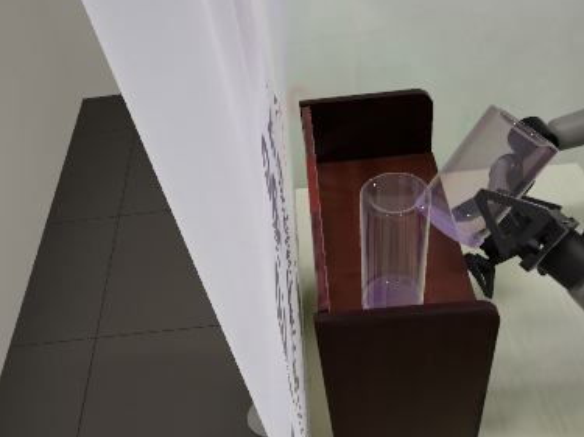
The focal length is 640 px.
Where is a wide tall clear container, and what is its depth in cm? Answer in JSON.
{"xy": [508, 140], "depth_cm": 69.8}
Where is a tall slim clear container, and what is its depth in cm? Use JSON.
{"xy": [401, 279], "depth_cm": 68.4}
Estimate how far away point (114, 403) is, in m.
1.938
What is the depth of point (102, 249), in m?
2.394
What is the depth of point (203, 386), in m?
1.943
